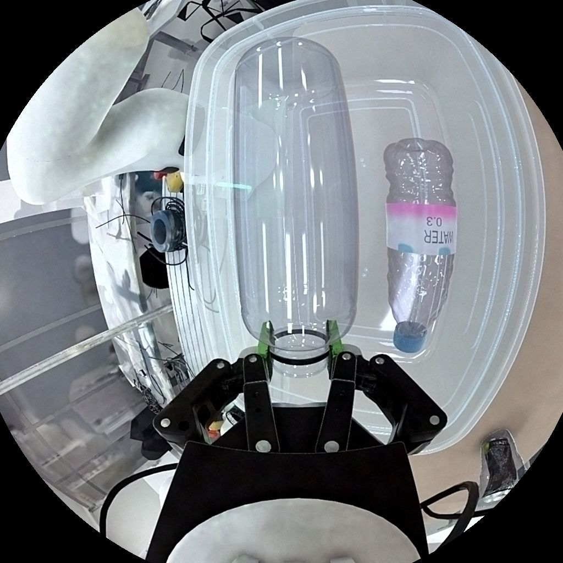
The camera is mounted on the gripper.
| depth reading for the clear plastic bottle at (300, 106) | 7.5 cm |
| point (248, 434)/point (183, 396) farther from lens | point (183, 396) |
| point (123, 155) depth (from camera) | 15.7 cm |
| point (401, 396) distance to camera | 8.2 cm |
| measured distance the clear plastic bottle at (300, 106) to point (155, 169) | 22.0 cm |
